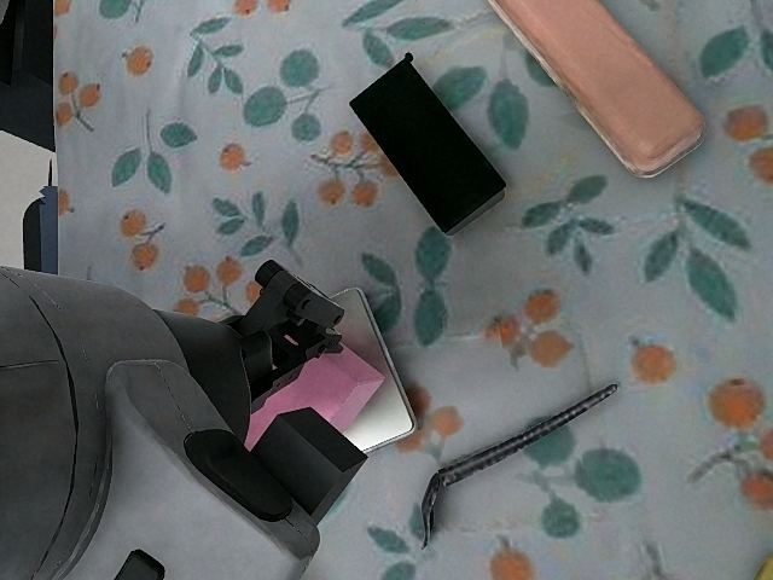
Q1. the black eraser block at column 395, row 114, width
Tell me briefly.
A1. The estimated width of the black eraser block at column 395, row 114 is 4.8 cm.

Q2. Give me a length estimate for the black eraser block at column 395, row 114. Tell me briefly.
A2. At full length, the black eraser block at column 395, row 114 measures close to 11.5 cm.

